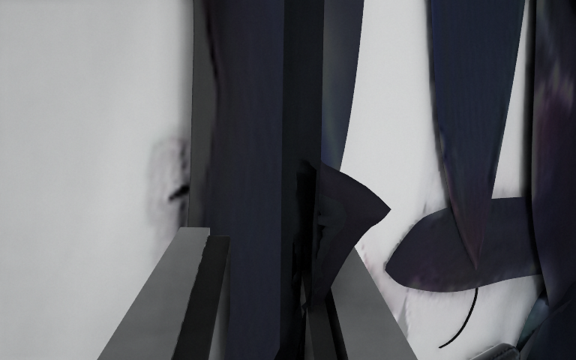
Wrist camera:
**Question:** Looking at this photo, what's the depth of the black strap seen at x=334, y=208? Roughly is fine.
**Answer:** 6cm.

**Question:** The spot at pixel x=172, y=54 — depth? Roughly is fine.
**Answer:** 11cm.

**Question:** Tell me which of the spot at pixel x=525, y=271 and the spot at pixel x=235, y=244 sits nearer to the lens.
**Answer:** The spot at pixel x=235, y=244.

**Question:** Which is nearer to us in this shot, the spot at pixel x=435, y=118 or the spot at pixel x=9, y=146?
**Answer:** The spot at pixel x=9, y=146.

